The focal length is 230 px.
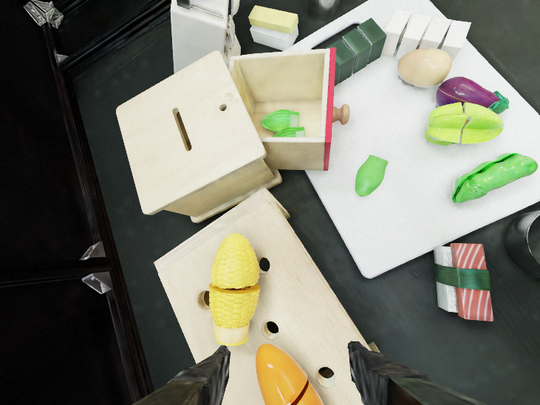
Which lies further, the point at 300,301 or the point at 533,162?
the point at 533,162

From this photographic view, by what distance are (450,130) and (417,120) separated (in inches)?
1.95

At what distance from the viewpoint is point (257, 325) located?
187 millimetres

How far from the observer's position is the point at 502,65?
0.304 meters

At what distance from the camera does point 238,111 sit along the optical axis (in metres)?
0.251

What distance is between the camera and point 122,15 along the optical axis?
494 mm

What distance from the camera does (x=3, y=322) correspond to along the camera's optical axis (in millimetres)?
241

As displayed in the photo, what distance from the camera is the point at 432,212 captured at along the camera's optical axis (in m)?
0.282

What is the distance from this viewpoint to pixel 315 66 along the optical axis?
279mm

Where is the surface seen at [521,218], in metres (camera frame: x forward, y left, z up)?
(0.257, -0.281, -0.018)

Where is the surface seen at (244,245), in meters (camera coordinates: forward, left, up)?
(0.173, 0.019, -0.032)

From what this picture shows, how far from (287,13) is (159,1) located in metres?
0.279

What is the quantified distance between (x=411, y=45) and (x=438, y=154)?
147mm

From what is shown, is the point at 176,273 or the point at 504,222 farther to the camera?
the point at 504,222

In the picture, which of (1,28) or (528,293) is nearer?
(528,293)

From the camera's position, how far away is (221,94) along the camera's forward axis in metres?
0.260

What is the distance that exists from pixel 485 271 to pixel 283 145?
0.245 metres
